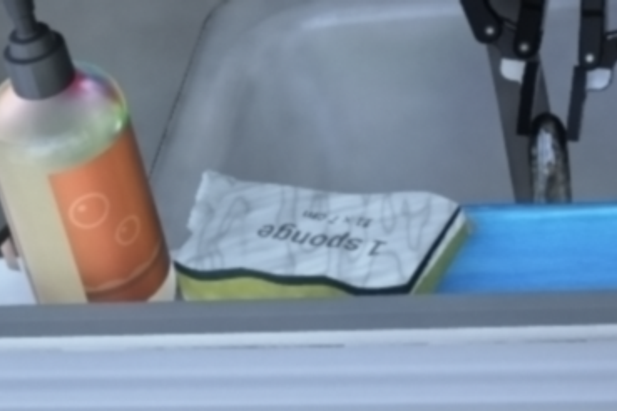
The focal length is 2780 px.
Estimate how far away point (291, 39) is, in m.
1.847
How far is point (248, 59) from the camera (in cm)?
183.3
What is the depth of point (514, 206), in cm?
125.2
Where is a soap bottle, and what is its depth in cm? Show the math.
Pixel: (59, 224)
Edge pixels: (5, 214), (146, 173)
Size in the image = sqrt((146 - 5)^2 + (214 - 173)^2) = 147 px
True size ≈ 6.5 cm
Depth = focal length * true size / size in the image = 2780 * 6.5 / 147 = 122.9 cm
